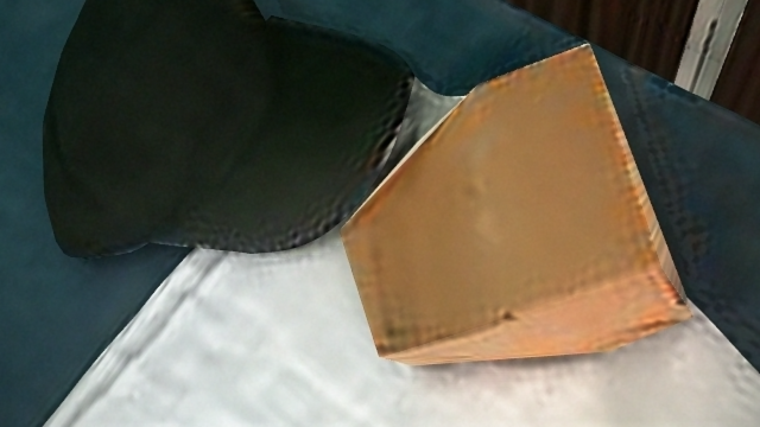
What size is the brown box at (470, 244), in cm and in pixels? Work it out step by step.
Actual size ≈ 13.8 cm
Edges: (357, 288), (642, 180)
Apparent size = sqrt((642 - 357)^2 + (288 - 180)^2) = 305 px
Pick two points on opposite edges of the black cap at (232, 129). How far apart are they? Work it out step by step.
Actual size ≈ 19.9 cm
Edges: (42, 129), (400, 129)
Apparent size = 400 - 42 = 358 px
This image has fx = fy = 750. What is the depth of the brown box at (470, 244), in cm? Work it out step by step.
Distance = focal length * actual size / apparent size = 750 * 13.8 / 305 = 33.9 cm
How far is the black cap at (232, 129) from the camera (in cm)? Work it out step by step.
Distance = focal length * actual size / apparent size = 750 * 19.9 / 358 = 41.7 cm
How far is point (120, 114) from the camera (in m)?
0.399
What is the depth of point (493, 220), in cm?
34.3
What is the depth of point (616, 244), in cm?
32.6
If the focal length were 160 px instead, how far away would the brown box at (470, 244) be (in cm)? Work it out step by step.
Distance = focal length * actual size / apparent size = 160 * 13.8 / 305 = 7.2 cm
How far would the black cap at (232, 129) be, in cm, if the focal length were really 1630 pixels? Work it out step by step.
Distance = focal length * actual size / apparent size = 1630 * 19.9 / 358 = 90.6 cm
